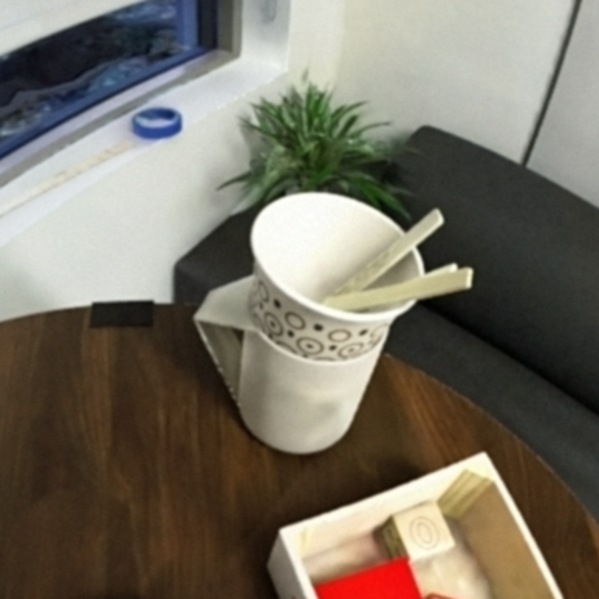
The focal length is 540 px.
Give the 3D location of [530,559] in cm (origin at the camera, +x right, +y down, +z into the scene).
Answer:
(13.4, 13.5, 26.1)

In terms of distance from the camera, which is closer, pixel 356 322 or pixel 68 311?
pixel 356 322

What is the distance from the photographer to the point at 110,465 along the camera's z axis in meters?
0.323

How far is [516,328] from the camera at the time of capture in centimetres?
126.8

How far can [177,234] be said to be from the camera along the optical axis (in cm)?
117.6

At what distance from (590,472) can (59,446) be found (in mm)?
1238

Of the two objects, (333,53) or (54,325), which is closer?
(54,325)

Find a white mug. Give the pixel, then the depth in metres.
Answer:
(284, 379), 0.290 metres

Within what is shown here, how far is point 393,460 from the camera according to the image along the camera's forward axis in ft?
1.170

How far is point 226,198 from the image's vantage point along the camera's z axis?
130.0cm

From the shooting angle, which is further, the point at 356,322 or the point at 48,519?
the point at 48,519

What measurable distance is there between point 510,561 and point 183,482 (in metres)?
0.208

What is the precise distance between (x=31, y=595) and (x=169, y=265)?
3.257 ft

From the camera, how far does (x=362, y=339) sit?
0.267 meters

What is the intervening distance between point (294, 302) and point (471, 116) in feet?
4.439

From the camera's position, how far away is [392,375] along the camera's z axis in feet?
1.339

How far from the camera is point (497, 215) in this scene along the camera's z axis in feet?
3.859

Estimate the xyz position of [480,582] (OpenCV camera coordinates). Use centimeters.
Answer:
(12.1, 16.9, 29.8)
